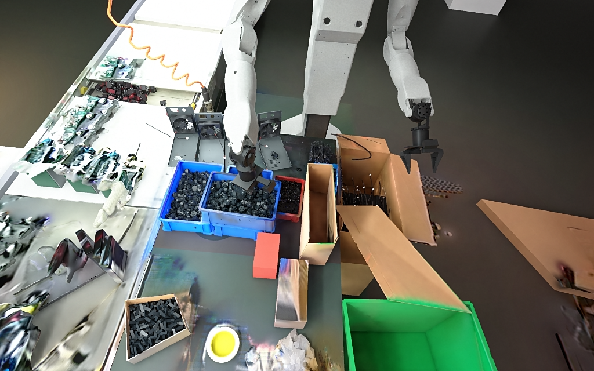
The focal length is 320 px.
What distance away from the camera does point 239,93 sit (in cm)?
102.0

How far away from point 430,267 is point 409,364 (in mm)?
463

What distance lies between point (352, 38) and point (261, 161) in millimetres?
640

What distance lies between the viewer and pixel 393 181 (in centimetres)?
151.4

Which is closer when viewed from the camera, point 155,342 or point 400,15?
point 155,342

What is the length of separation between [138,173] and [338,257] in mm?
877

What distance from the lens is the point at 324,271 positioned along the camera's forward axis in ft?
3.88

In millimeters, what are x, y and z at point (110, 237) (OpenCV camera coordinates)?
(-596, 168, 1021)

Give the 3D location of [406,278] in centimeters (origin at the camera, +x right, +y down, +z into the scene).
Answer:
(39.9, 33.9, 116.5)

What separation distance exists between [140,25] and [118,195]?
1.39 m

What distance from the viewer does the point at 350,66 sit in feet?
4.60

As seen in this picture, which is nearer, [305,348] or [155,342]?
[155,342]

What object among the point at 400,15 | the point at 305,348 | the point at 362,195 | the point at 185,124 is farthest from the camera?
the point at 362,195

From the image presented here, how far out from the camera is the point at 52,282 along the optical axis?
1072mm

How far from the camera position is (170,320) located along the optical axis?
976mm

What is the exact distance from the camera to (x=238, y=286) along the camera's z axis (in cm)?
111.6

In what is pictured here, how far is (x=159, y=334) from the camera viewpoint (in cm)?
94.9

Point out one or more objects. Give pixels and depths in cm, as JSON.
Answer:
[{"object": "cardboard sheet", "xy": [410, 274], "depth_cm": 117.8}, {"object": "carton", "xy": [294, 287], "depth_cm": 103.8}]
